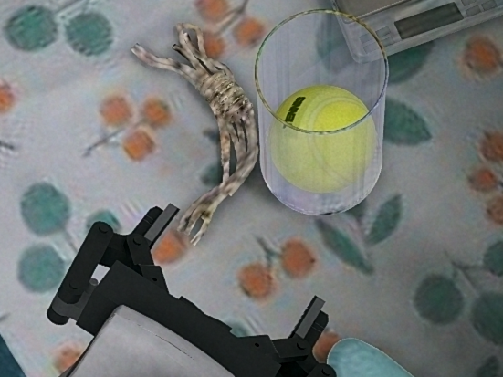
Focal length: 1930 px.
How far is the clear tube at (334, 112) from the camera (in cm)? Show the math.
Physical size ≈ 7.2 cm
Endpoints: (258, 112), (384, 112)
Size in pixels = 384 - 258 = 126 px
Distance = focal length * physical size / size in pixels = 1930 * 7.2 / 126 = 110.3 cm
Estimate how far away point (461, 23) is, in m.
1.241
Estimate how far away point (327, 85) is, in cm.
119.7
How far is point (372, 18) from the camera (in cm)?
124.5
